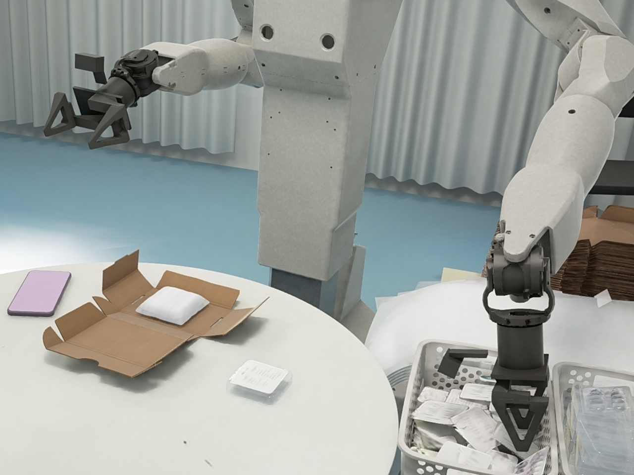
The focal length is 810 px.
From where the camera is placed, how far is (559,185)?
1.049 metres

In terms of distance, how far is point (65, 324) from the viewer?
3.830 ft

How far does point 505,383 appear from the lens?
1.012 metres

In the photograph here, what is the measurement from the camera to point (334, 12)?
55.70 inches

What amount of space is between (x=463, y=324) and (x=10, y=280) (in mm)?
758

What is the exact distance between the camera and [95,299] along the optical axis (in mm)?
1251

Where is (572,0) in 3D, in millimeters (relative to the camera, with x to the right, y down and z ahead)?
(403, -374, 1276)

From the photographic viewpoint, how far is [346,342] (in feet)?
4.121

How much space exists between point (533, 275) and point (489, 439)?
0.233 metres

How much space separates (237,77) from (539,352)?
3.117 feet

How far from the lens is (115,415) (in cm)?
103.7

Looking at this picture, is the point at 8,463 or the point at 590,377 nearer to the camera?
the point at 8,463

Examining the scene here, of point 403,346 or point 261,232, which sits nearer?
point 403,346

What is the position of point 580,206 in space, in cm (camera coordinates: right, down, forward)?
(34.8, -4.1, 106.9)

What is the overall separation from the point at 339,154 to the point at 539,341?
0.673 meters

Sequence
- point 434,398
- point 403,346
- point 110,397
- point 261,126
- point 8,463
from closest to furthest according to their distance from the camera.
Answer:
point 8,463, point 110,397, point 434,398, point 403,346, point 261,126

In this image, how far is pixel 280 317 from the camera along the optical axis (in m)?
1.309
